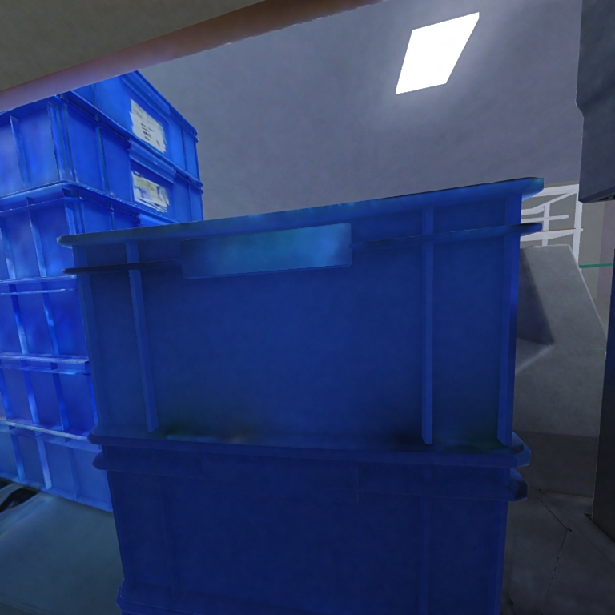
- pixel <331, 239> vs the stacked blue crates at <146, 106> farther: stacked blue crates at <146, 106>
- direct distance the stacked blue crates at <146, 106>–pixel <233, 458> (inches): 32.0
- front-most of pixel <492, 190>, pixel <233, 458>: pixel <492, 190>
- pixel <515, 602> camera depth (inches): 8.0
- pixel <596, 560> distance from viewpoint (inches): 9.1
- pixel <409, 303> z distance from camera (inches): 5.1
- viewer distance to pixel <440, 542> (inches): 5.7
